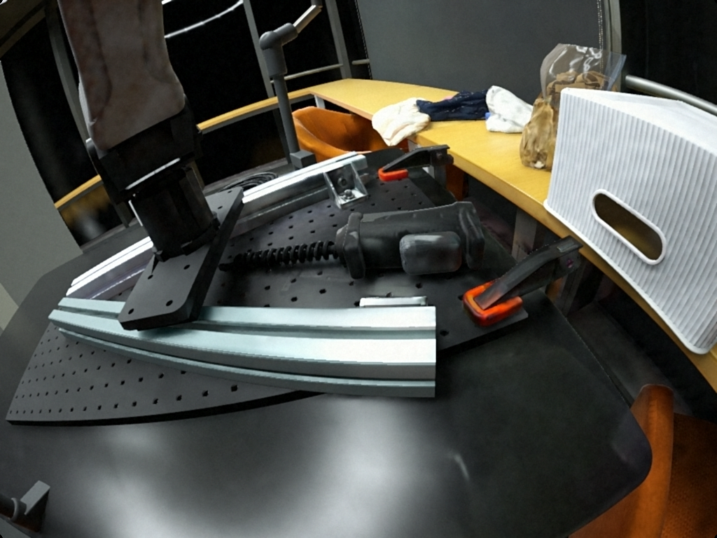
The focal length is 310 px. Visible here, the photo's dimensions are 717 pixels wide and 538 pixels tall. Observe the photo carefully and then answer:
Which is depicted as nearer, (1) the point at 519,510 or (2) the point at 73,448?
(1) the point at 519,510

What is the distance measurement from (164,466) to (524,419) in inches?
9.66

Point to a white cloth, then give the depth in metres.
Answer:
(509,117), 0.605 metres

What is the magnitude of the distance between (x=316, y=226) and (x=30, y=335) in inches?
22.90

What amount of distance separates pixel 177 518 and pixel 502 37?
4.358 feet

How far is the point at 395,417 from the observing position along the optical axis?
17.3 centimetres

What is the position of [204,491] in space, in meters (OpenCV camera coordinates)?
(-0.100, 0.144, 0.145)

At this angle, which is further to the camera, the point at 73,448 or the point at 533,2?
the point at 533,2

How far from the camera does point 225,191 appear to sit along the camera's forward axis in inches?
12.81

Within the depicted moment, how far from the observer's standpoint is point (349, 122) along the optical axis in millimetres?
1302

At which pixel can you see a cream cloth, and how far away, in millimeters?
(402,115), 711 millimeters

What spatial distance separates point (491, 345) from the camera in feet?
0.65

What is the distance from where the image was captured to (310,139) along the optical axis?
903 mm

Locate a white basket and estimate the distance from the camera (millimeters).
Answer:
(621, 144), 198 millimeters

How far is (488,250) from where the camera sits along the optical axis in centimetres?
27.6

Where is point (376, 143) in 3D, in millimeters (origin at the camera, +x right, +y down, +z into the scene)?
(85, -595, 1372)

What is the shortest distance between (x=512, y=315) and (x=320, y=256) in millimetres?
172

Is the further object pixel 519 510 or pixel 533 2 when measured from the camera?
pixel 533 2

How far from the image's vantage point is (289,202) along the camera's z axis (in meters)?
0.38

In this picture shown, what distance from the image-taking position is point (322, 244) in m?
0.28
